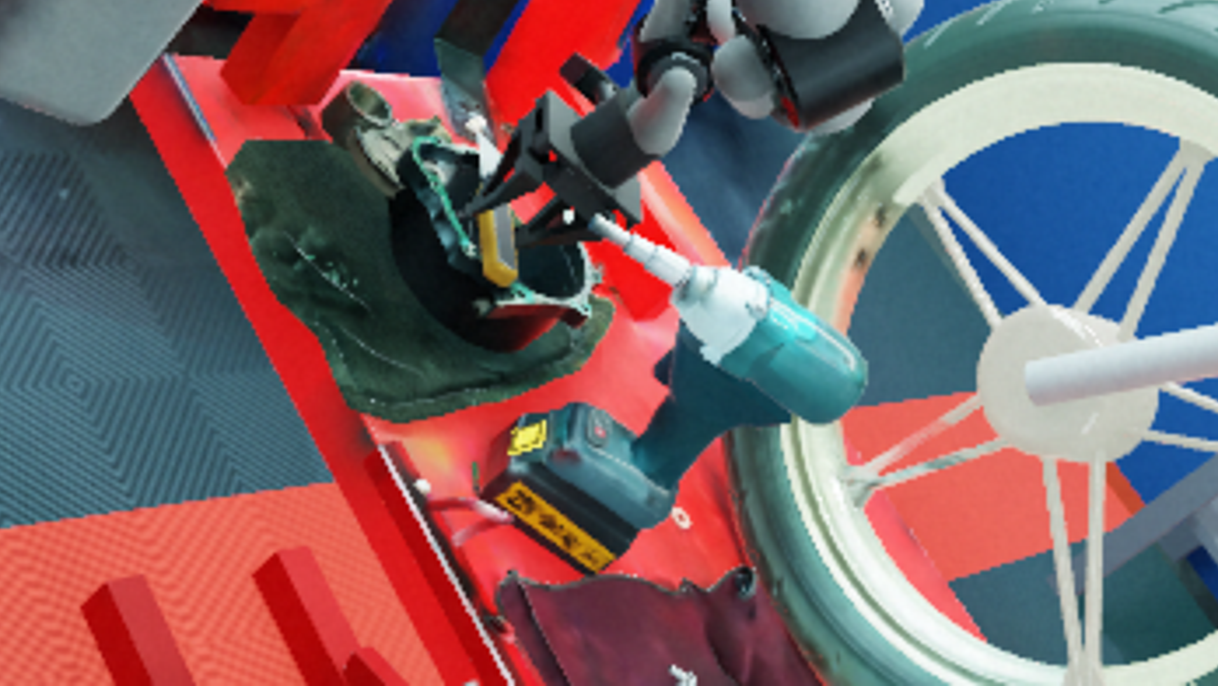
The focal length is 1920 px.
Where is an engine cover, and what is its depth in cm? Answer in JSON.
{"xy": [551, 292], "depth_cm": 151.3}
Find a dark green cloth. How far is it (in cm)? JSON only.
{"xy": [344, 236], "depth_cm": 144.7}
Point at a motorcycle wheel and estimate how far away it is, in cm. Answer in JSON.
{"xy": [810, 488], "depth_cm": 147.7}
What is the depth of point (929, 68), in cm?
146.3
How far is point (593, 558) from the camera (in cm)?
134.1
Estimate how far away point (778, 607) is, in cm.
146.6
